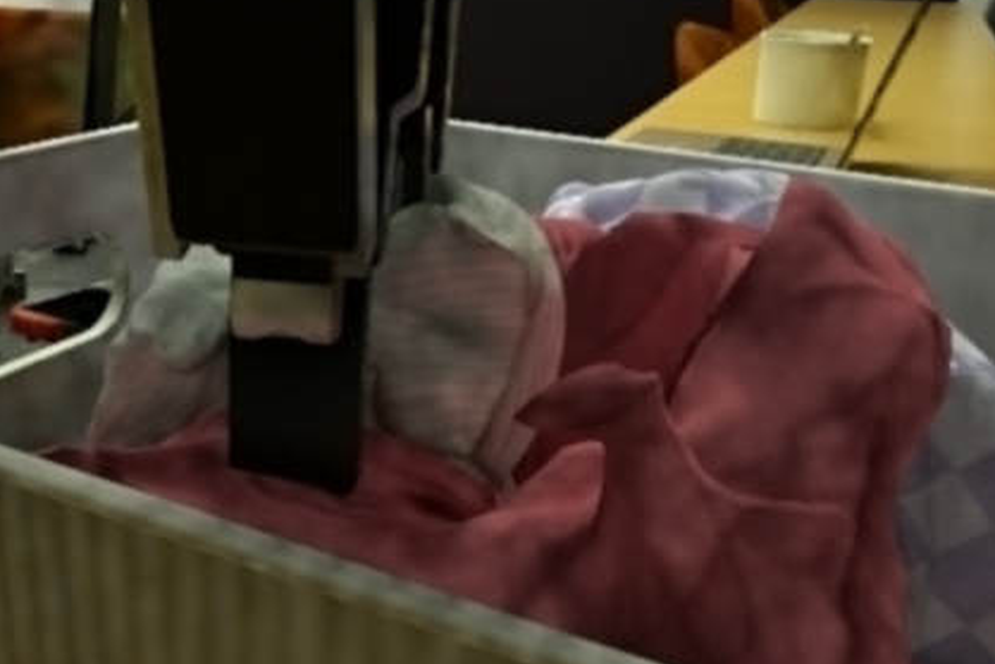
<question>I'd like the distance from the camera to the white container at <826, 99>.</question>
<answer>1.39 m</answer>
<question>how wide would u say the white container at <826, 99> is</question>
<answer>0.11 m</answer>
